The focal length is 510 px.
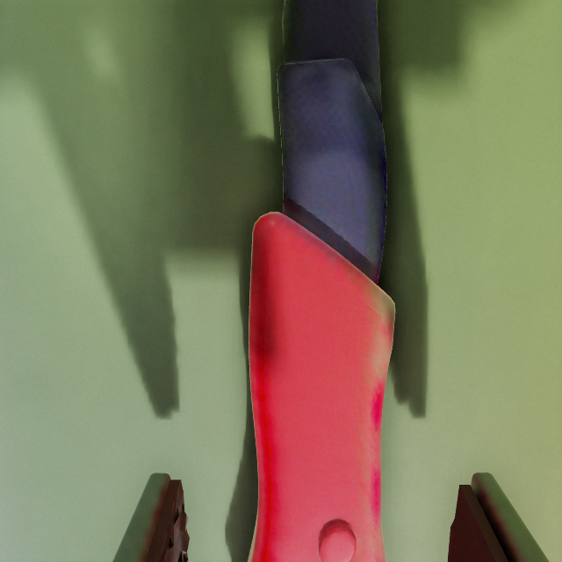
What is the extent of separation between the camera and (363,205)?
0.105 m

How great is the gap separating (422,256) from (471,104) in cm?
3.5

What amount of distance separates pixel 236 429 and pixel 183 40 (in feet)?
0.293

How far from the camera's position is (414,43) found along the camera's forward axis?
4.30 inches

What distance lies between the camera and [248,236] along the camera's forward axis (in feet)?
0.379

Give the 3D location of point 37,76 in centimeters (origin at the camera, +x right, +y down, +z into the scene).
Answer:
(-5.3, -4.4, 11.0)

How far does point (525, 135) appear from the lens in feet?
0.368

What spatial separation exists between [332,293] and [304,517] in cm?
4.9

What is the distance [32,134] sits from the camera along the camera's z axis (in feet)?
0.367

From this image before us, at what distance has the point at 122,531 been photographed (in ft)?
0.415

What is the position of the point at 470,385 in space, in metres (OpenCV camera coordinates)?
(0.045, 0.025, 0.121)

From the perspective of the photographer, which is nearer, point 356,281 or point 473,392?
point 356,281

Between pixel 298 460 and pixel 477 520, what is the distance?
1.42 inches

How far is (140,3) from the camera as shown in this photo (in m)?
0.108

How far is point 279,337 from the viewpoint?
0.102 metres

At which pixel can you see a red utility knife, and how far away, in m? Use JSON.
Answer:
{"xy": [318, 431], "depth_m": 0.105}

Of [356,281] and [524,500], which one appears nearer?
[356,281]
